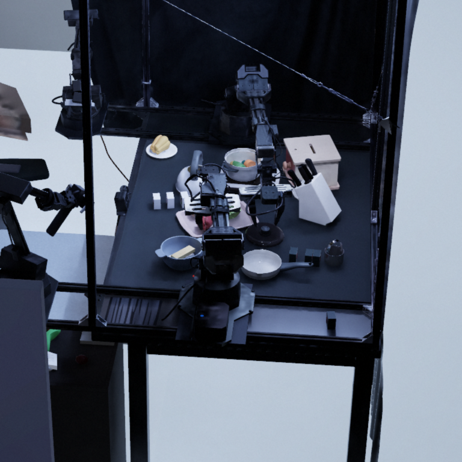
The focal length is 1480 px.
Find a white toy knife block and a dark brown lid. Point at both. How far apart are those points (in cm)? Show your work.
White toy knife block: pixel (313, 200), depth: about 434.5 cm
Dark brown lid: pixel (271, 231), depth: about 432.2 cm
Offset across the image: about 15.4 cm
Depth offset = 434.5 - 432.2 = 2.3 cm
Distance = sqrt(offset across the image^2 + depth offset^2) = sqrt(15.4^2 + 2.3^2) = 15.6 cm
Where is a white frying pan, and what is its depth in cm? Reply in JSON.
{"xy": [269, 269], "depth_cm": 418.4}
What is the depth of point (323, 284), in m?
4.134
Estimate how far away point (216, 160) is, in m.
4.676
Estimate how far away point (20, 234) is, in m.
3.918
